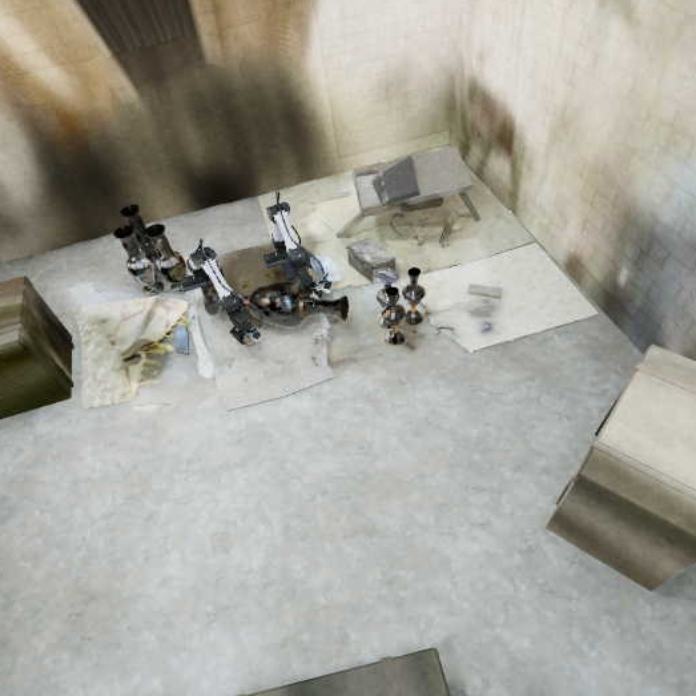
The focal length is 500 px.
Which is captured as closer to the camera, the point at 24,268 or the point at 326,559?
the point at 326,559

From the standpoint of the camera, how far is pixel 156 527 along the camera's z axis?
1936 millimetres

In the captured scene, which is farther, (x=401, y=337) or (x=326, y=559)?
(x=401, y=337)

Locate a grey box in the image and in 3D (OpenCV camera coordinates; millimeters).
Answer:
(375, 257), at (151, -479, 2718)

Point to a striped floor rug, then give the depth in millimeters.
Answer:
(103, 345), 2619 millimeters

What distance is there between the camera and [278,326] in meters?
2.59

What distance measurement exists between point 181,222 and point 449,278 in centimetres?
176.9

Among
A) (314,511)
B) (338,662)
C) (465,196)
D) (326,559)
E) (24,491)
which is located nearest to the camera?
(338,662)

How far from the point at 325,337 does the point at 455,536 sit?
1.14m

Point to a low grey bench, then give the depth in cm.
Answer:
(381, 182), 278.5 cm

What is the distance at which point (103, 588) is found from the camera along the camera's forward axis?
70.66 inches

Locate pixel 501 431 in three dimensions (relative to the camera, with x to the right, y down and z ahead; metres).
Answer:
(0.649, 0.357, 2.091)

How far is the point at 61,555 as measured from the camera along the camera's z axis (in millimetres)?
1892

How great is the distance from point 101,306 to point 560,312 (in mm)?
2459

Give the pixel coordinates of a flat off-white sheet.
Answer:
[536, 301]

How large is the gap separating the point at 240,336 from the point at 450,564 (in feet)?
4.51

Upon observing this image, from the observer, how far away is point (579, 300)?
8.297 ft

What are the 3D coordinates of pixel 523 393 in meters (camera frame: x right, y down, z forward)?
(0.781, 0.204, 2.208)

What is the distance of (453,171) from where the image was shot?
2849 millimetres

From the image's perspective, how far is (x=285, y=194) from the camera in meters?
3.38

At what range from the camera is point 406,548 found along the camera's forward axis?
5.910 feet
